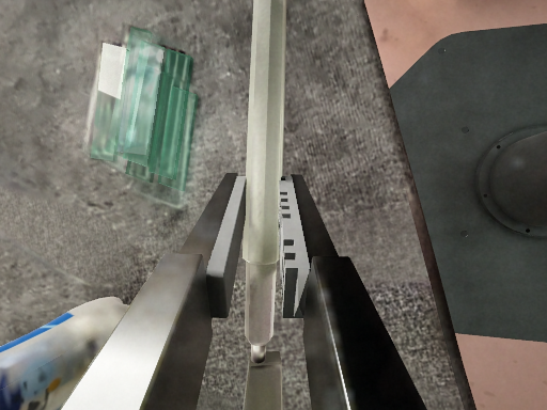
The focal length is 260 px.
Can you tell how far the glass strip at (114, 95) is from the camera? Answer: 9 in
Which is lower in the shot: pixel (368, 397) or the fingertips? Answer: pixel (368, 397)
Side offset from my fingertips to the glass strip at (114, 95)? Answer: left: 5 in
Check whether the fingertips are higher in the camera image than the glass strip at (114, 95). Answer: no
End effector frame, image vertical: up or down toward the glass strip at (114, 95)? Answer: up
